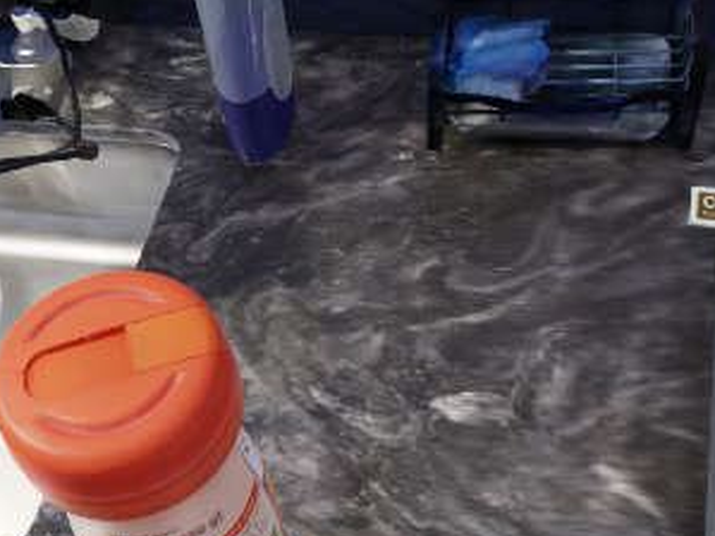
**Question:** Pick the farther one: the dish soap bottle located at 252,10 or the spot at pixel 352,77.
**Answer:** spot at pixel 352,77

**Question:** Please compute the straight-line distance between the sponge holder located at 445,1 and the spot at pixel 333,1. Report lengths in inches. A rough figure will do. Number only.
**Answer:** 5

**Question:** What's the distance from my viewpoint to the sponge holder located at 445,1? Report lengths in inches. A rough figure will do. Number only.
**Answer:** 31

**Question:** Estimate the camera's range to the spot at pixel 500,273. Report lengths in inches. A rough figure will do. Number only.
**Answer:** 29

**Question:** Tell me the distance from the camera to the blue sponge located at 517,53. Report lengths in inches. A rough figure will do. Number only.
**Answer:** 30

**Question:** When you look at this photo, can you tell me which of the two, the spot at pixel 584,39 or the spot at pixel 94,501, is positioned farther away from the camera that took it?
**Answer:** spot at pixel 584,39

**Question:** Depth of the spot at pixel 288,494 from the viewer? Report lengths in inches. A rough figure will do. Number only.
**Answer:** 25

